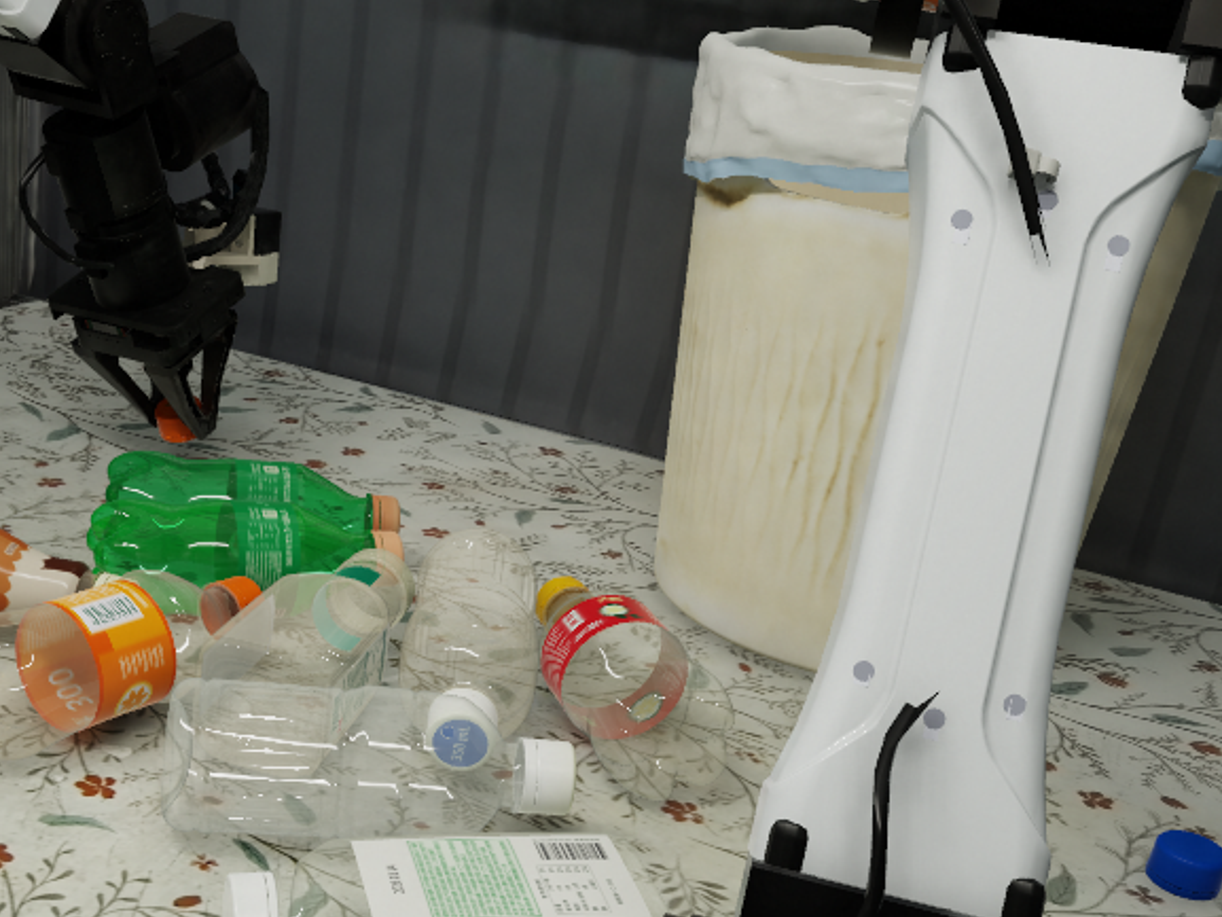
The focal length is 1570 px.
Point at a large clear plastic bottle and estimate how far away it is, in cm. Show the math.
Position in the image: (424, 738)
Endpoints: (163, 753), (525, 769)
Size in pixels = sqrt((525 - 163)^2 + (769 - 753)^2) = 362 px
Real size: about 14.2 cm
Depth = focal length * real size / size in pixels = 1570 * 14.2 / 362 = 61.6 cm
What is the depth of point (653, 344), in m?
1.153
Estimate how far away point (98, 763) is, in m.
0.671
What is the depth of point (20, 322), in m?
1.267
